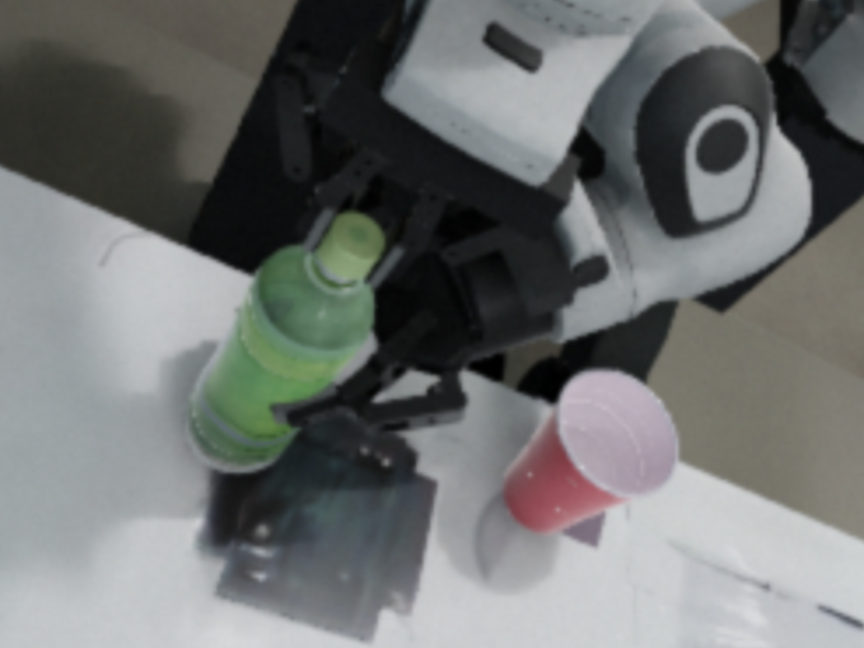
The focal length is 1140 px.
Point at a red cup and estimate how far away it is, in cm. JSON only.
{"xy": [568, 481], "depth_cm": 73.1}
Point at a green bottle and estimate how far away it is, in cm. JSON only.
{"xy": [253, 369], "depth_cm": 61.1}
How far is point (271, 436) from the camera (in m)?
0.67
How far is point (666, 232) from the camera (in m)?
0.66
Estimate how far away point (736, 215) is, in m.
0.65
